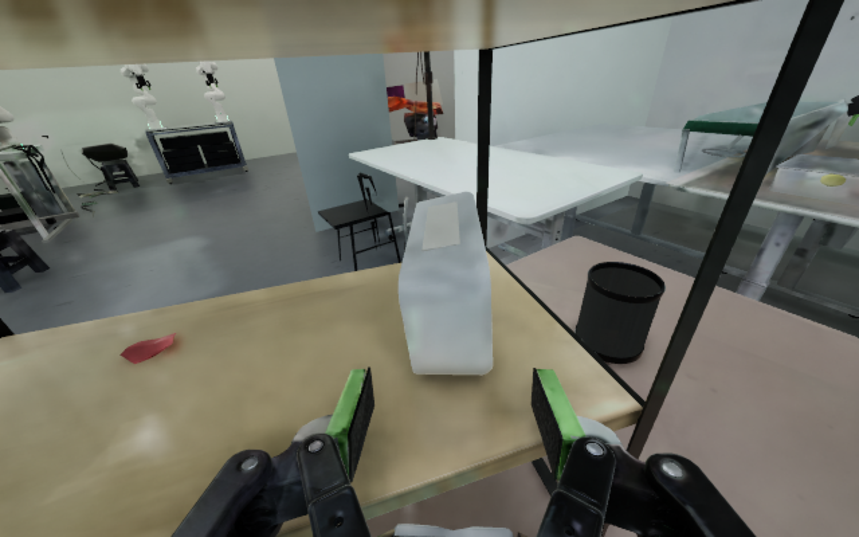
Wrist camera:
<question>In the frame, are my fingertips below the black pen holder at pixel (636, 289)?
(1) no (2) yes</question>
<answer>(2) yes</answer>
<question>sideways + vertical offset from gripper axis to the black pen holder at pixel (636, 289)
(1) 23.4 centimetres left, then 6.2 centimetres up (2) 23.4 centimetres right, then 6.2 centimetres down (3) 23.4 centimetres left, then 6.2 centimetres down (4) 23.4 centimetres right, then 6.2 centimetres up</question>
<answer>(2) 23.4 centimetres right, then 6.2 centimetres down</answer>
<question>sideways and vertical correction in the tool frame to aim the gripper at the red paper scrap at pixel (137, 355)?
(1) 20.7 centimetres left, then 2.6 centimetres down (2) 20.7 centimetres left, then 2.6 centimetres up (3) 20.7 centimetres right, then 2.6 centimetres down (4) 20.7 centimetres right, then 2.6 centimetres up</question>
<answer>(1) 20.7 centimetres left, then 2.6 centimetres down</answer>
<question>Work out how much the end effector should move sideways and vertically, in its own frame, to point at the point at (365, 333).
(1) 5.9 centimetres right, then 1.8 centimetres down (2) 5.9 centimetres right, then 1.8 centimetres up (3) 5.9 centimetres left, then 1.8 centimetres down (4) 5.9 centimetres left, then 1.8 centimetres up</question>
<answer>(3) 5.9 centimetres left, then 1.8 centimetres down</answer>
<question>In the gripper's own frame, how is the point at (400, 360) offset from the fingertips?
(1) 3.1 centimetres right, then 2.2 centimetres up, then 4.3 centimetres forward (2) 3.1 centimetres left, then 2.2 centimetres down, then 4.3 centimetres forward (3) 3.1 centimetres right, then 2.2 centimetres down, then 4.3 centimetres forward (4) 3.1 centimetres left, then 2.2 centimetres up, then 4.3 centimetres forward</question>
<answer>(2) 3.1 centimetres left, then 2.2 centimetres down, then 4.3 centimetres forward</answer>
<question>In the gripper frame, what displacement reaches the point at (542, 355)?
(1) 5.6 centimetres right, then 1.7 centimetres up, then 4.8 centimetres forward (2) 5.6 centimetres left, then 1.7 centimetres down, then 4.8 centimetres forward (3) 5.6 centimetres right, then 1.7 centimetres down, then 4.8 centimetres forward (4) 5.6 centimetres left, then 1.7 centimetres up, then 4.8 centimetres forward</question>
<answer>(3) 5.6 centimetres right, then 1.7 centimetres down, then 4.8 centimetres forward</answer>
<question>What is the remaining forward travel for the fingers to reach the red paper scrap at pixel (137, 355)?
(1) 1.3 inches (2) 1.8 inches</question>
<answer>(2) 1.8 inches</answer>
